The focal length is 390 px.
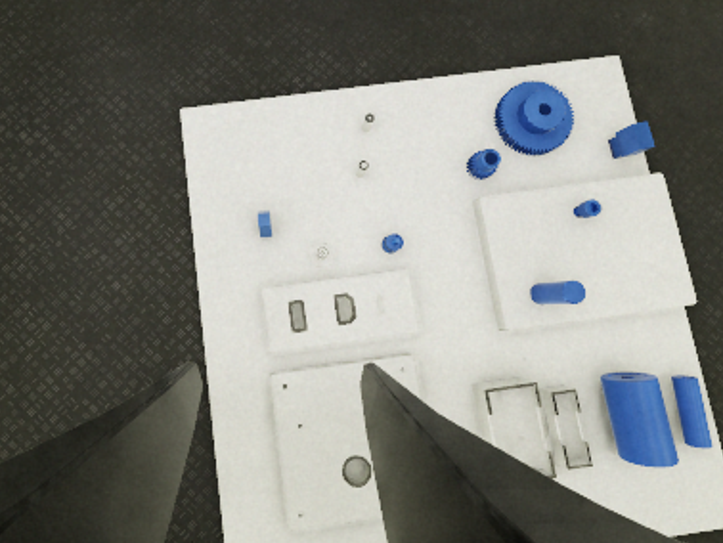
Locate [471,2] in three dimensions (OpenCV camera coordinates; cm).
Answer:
(9.3, -24.4, 36.2)

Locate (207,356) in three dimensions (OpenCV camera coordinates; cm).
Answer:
(-12.4, 6.6, 28.6)

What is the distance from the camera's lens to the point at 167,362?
286mm

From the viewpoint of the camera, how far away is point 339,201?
1.039 ft

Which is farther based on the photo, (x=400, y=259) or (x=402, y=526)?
(x=400, y=259)

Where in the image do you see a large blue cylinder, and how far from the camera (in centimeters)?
(655, 446), 30.9 centimeters

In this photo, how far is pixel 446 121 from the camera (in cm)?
34.0

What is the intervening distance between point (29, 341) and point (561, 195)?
438 mm

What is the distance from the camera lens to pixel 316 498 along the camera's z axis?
0.285 meters

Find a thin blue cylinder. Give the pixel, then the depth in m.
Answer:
(693, 434), 0.338 m

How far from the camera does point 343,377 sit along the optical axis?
0.296 meters

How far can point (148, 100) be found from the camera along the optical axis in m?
0.300

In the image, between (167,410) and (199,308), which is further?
(199,308)

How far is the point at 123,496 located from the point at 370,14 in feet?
1.290

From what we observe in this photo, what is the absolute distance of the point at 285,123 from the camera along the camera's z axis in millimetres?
314

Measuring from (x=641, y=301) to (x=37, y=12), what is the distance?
0.558m

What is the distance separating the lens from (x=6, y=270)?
0.877 ft

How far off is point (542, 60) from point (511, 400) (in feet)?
0.962

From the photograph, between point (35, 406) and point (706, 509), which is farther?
point (706, 509)
